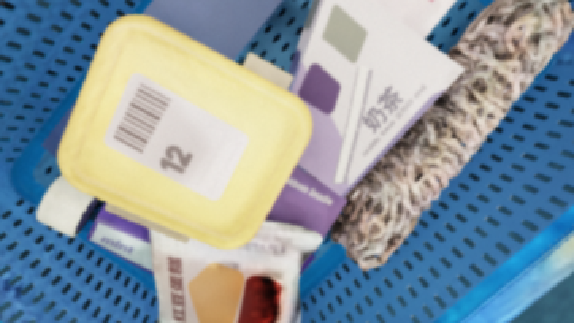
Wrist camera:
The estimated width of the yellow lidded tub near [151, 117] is 8.6 centimetres.
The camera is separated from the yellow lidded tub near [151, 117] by 15.4 centimetres.
